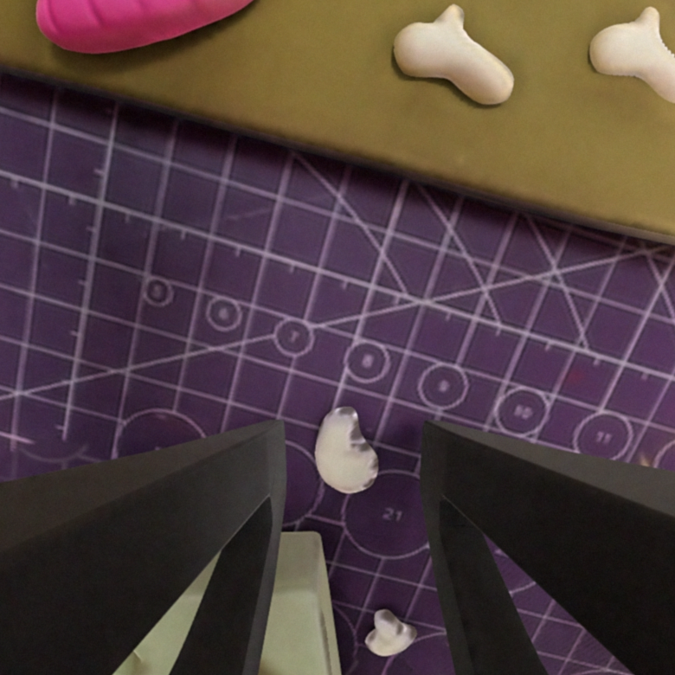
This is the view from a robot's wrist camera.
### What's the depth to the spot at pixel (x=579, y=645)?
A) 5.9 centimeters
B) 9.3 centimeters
B)

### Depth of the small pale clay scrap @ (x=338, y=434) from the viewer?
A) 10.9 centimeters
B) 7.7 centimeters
B)

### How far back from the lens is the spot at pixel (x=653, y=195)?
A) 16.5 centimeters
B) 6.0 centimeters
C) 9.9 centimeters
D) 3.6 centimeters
B)

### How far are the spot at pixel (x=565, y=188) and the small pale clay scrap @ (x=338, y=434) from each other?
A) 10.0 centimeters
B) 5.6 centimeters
B)

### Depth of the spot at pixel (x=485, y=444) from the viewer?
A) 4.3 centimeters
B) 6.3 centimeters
A)

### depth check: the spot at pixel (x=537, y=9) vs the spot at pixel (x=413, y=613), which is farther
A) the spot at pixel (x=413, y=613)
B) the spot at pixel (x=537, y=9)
A)

